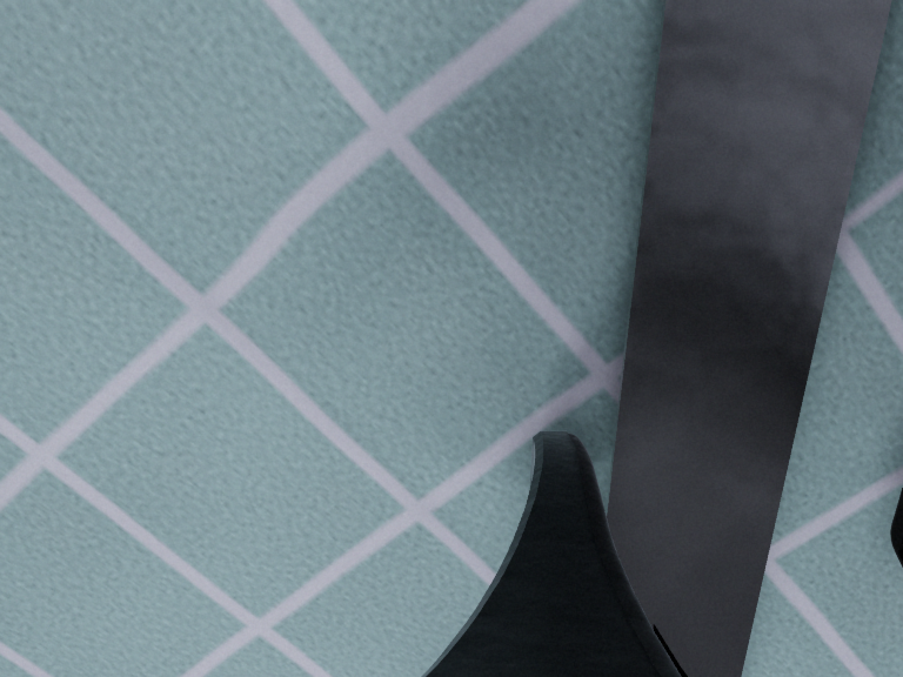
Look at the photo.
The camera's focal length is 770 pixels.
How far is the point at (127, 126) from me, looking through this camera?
about 10.5 centimeters
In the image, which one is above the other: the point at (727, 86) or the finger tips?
the point at (727, 86)
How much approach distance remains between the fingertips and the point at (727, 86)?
about 0.7 centimeters
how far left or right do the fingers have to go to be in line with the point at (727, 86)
left by 0.8 centimeters
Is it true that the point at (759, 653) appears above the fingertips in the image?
no
